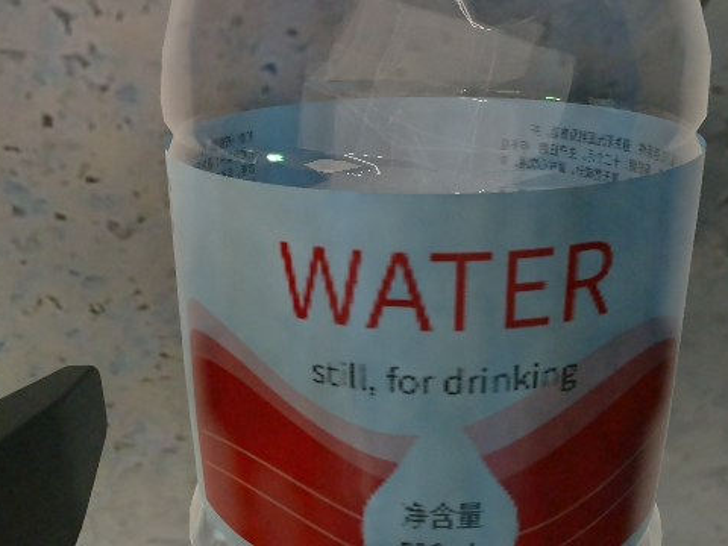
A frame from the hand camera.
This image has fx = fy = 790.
Compute the depth of the point at (293, 231) in camera coordinates. Answer in metres. A rough figure will do. Tell me briefly.
=> It's about 0.07 meters away.
What's the depth of the point at (237, 323) in this frame (metres)? A rough figure will do. Tell me briefly.
=> Around 0.08 meters.
I need the actual distance from the point at (669, 275) to the point at (237, 323), not the on-screen one. Answer in metres. A rough figure will do. Tell me briefly.
=> Estimated: 0.05 meters.
Distance from the point at (639, 200) to the point at (293, 231) (metres)? A rough figure will do. Tell me briefly.
=> That's roughly 0.03 meters.
